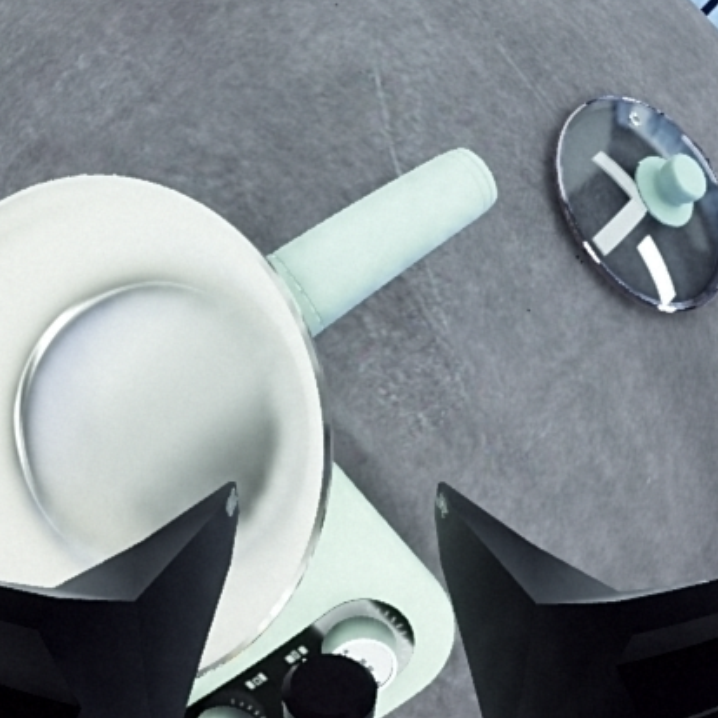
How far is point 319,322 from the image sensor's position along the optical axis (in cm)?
15.2

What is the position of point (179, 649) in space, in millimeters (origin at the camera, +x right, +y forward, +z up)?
(-35, 82, -58)

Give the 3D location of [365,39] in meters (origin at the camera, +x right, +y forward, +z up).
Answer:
(0.009, 0.286, 0.218)

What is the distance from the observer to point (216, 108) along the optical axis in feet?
0.900

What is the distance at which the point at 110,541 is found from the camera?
19.0 cm

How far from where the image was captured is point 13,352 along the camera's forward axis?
18.2cm

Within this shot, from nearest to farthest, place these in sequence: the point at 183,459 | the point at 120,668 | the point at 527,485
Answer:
the point at 120,668, the point at 183,459, the point at 527,485

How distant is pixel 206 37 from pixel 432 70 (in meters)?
0.156

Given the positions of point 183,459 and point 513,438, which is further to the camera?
point 513,438

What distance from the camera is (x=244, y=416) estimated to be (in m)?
0.200

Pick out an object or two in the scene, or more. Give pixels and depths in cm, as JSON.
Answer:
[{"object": "clear lid", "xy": [611, 190], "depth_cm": 27.0}]

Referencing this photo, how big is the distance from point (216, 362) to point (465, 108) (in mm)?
225

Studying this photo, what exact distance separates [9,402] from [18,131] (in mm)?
216

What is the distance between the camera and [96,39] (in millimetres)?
274

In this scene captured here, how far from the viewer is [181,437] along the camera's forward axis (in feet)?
0.646

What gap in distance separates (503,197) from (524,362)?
10.1 centimetres

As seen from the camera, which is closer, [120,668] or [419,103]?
[120,668]

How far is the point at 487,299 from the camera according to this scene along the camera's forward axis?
27.5 centimetres
